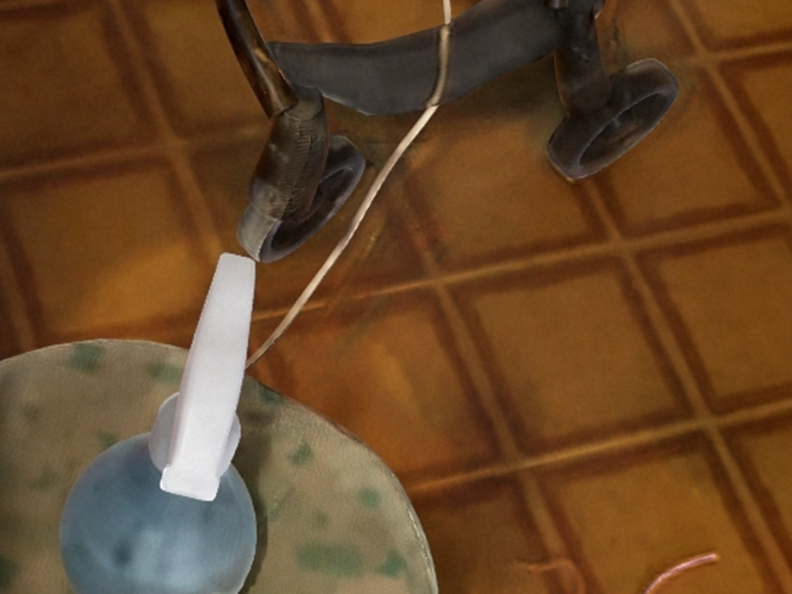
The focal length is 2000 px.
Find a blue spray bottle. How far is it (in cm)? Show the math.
Pixel: (145, 543)
Edges: (64, 506), (246, 575)
Size in pixels = sqrt((246 - 64)^2 + (575 - 506)^2) = 195 px
True size ≈ 7.9 cm
Depth = focal length * true size / size in pixels = 2000 * 7.9 / 195 = 81.0 cm
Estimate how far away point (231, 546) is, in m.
0.793
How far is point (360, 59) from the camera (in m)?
1.721
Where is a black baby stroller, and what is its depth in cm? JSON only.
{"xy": [280, 197], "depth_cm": 176.3}
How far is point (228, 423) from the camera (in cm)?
71.7
